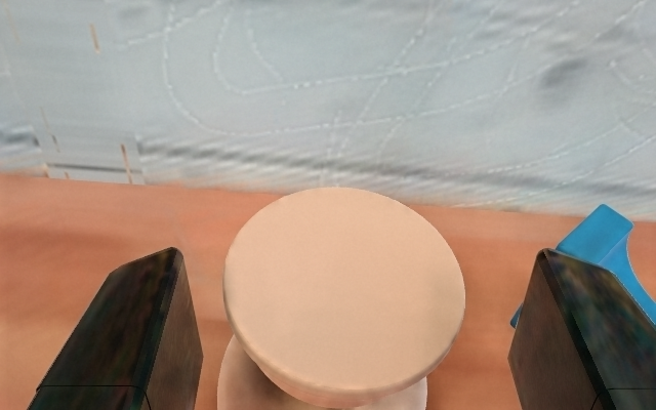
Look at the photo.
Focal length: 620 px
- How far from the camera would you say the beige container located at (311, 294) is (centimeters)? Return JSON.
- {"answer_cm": 10.0}
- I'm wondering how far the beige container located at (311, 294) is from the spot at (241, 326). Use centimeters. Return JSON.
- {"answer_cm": 1.2}
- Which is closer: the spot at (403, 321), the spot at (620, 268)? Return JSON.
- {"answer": "spot at (403, 321)"}
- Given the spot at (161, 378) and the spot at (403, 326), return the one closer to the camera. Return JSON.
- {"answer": "spot at (161, 378)"}
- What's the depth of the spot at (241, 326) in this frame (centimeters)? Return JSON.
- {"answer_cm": 9.5}
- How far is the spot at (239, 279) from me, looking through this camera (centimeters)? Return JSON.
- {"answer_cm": 10.1}
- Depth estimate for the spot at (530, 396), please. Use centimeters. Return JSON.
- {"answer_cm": 9.2}
